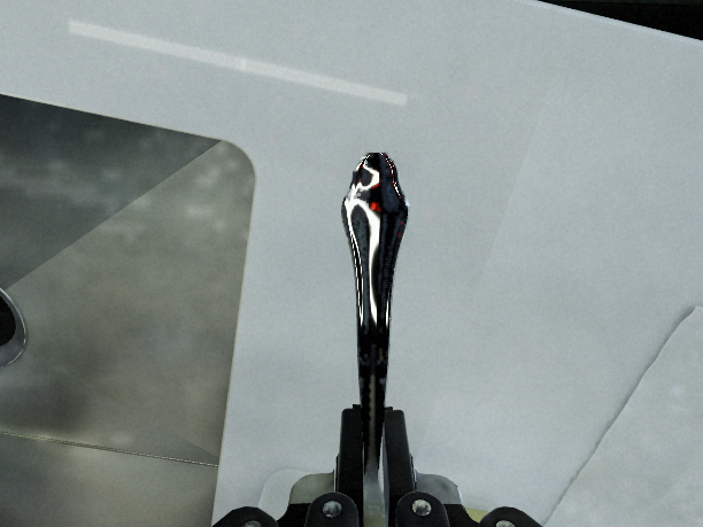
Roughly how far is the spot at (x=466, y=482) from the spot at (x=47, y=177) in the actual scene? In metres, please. 0.396 meters
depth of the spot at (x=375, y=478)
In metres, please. 0.167 meters
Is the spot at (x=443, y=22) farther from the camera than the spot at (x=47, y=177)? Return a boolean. false
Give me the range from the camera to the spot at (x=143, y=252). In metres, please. 0.454 meters
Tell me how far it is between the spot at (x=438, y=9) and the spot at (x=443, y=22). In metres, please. 0.005 meters
